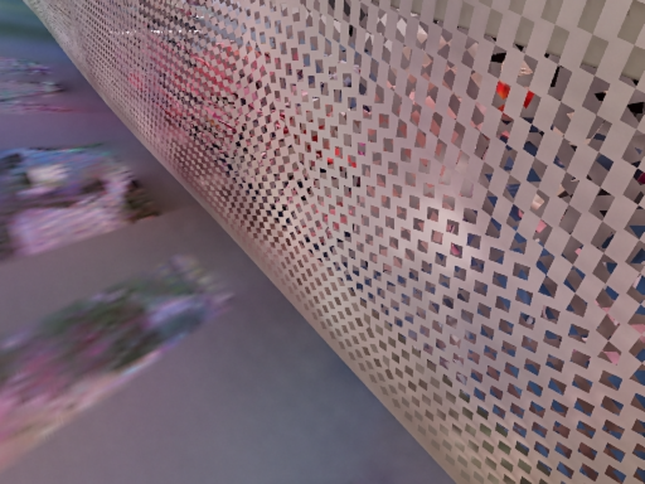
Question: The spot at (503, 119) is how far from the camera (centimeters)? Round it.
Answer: 68

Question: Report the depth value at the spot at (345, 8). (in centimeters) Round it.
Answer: 189

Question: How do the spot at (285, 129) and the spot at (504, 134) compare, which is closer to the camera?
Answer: spot at (285, 129)

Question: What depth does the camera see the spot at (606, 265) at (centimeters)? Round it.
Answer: 41

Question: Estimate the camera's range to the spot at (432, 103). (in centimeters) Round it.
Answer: 27

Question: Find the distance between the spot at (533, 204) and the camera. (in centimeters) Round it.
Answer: 47

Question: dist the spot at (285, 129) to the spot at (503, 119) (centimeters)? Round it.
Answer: 39

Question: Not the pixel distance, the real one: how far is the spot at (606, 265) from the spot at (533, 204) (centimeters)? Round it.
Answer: 10

